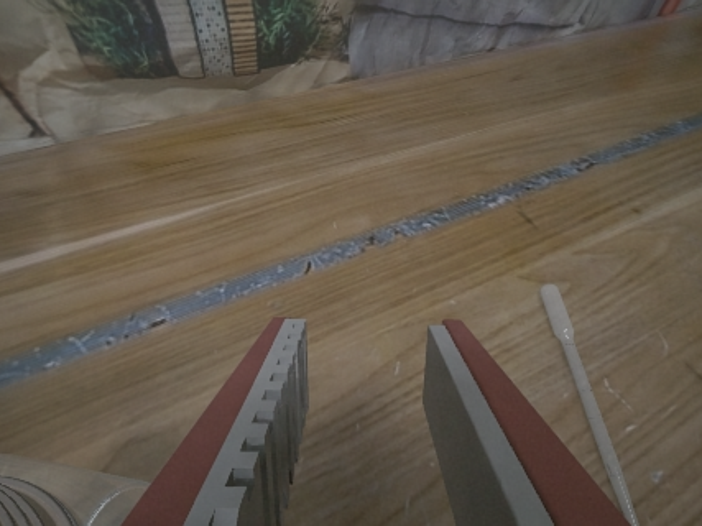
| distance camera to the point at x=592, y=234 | 28.9 centimeters |
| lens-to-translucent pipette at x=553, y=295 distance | 23.8 centimeters |
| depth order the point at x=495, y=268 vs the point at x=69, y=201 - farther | the point at x=69, y=201 |
